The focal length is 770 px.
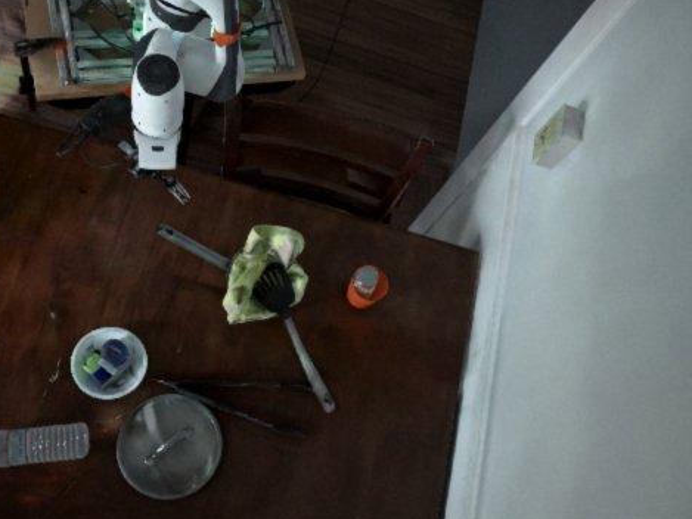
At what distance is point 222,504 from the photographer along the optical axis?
4.685 feet

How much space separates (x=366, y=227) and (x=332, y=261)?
0.116m

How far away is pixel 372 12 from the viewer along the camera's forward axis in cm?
288.0

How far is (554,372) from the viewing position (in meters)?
1.252

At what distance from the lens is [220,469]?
144.9cm

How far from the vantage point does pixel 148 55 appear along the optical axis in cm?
124.5

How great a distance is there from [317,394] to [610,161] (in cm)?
70.4

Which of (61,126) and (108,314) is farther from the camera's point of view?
(61,126)

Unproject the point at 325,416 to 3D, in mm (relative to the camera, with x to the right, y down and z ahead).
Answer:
(-41, 312, 1532)

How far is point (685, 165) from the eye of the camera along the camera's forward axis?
1.047 metres

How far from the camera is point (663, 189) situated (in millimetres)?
1085

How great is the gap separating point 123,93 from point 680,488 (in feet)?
3.623

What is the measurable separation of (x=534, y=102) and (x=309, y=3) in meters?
1.405

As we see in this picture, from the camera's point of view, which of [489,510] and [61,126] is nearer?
[489,510]

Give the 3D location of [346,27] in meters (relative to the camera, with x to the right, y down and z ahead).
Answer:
(0.000, -0.855, 2.826)

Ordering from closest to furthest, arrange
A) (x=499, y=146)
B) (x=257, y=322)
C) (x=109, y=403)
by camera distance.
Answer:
(x=109, y=403)
(x=257, y=322)
(x=499, y=146)

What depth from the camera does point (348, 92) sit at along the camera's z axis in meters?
2.731

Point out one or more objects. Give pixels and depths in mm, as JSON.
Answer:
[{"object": "green cloth", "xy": [242, 270], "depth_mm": 1507}, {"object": "clear water bottle", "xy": [42, 444], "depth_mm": 1332}, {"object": "chair", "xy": [362, 143], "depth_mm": 1620}, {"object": "pot lid", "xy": [165, 462], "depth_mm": 1420}]
